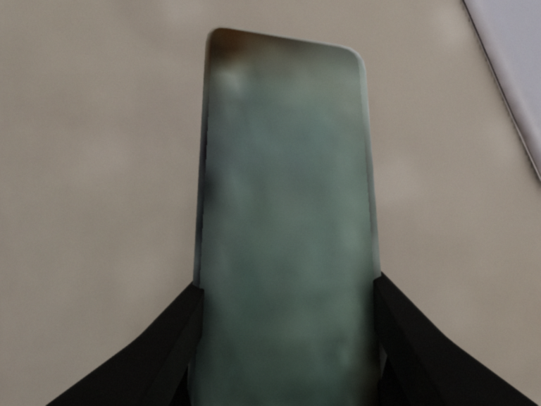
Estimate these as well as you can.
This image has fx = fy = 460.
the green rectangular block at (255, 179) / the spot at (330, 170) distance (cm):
1.8
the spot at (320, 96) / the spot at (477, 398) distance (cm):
7.3
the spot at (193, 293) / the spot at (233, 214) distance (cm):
2.0
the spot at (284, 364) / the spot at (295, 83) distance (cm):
6.5
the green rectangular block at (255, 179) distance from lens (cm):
10.8
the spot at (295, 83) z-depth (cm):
11.2
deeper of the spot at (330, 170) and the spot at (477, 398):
spot at (330, 170)
